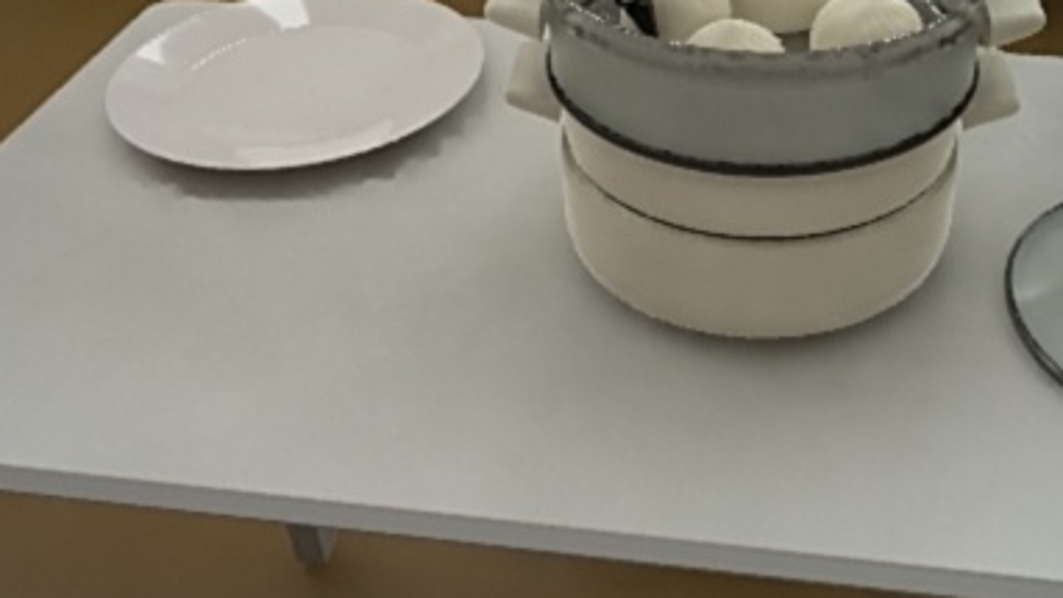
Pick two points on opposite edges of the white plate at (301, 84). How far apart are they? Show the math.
Real size ≈ 31.5 cm
Edges: (106, 105), (483, 51)
Apparent size = √((483 − 106)² + (105 − 51)²) = 381 px
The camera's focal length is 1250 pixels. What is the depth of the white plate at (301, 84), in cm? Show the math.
Depth = focal length × real size / apparent size = 1250 × 31.5 / 381 = 103.3 cm
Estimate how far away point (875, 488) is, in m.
0.734
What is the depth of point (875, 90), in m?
0.728
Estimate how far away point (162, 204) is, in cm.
96.4
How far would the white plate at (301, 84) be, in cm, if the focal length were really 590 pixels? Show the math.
Depth = focal length × real size / apparent size = 590 × 31.5 / 381 = 48.8 cm
